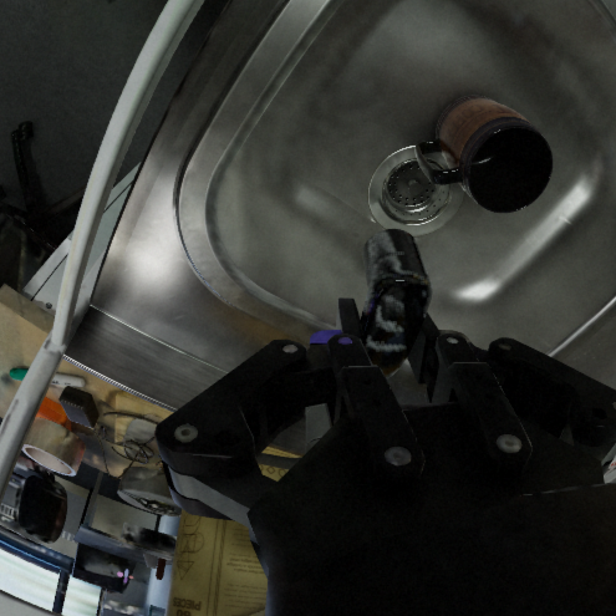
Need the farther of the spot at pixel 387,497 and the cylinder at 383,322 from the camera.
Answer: cylinder at 383,322
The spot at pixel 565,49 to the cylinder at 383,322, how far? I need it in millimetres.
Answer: 341
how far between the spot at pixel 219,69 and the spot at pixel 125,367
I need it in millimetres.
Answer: 264
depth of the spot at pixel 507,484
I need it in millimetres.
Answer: 68
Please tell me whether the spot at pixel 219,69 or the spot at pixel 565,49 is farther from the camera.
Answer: spot at pixel 565,49
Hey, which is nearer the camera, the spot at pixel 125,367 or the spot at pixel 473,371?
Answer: spot at pixel 473,371
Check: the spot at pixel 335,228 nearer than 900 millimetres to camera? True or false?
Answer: true
